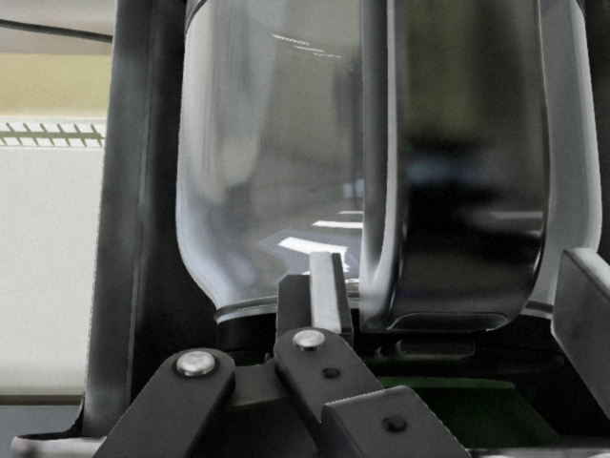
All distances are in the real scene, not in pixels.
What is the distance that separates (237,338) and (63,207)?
418mm

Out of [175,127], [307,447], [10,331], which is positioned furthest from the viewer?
[10,331]

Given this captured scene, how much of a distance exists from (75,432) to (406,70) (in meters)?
0.177

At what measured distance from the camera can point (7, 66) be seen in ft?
1.809

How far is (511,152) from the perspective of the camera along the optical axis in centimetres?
13.4

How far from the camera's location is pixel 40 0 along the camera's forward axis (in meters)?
0.638

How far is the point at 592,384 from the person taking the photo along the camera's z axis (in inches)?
5.62

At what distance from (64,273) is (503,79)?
0.506 metres

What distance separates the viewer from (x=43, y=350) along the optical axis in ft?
1.862

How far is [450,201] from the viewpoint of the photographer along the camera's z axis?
0.439 feet

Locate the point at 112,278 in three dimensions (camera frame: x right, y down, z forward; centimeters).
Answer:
(-6.9, 1.8, 25.9)

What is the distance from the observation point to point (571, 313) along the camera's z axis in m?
0.154

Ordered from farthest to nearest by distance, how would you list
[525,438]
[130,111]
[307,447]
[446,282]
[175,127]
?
1. [175,127]
2. [130,111]
3. [525,438]
4. [446,282]
5. [307,447]

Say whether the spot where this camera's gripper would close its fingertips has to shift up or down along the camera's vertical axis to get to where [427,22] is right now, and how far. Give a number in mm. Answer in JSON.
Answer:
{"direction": "up", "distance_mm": 53}

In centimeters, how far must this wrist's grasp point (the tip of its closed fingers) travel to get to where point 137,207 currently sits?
13.6

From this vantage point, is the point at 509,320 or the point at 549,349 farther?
the point at 549,349

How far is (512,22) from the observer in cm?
14.1

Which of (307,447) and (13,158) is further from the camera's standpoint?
(13,158)

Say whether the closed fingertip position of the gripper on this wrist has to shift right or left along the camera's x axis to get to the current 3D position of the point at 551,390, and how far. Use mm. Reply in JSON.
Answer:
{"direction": "right", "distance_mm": 66}

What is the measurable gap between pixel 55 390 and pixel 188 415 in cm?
50.1

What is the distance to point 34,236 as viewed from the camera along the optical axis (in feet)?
1.931

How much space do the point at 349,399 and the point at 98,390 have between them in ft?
0.572

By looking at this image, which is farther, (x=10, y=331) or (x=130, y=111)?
(x=10, y=331)

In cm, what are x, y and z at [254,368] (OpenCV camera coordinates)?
(-0.9, 2.3, 12.1)

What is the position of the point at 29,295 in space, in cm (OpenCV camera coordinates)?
(-22.0, 5.3, 57.7)

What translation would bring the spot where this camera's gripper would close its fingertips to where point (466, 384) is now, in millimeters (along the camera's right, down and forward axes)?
(14, 32, 41)

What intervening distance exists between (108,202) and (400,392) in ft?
0.629
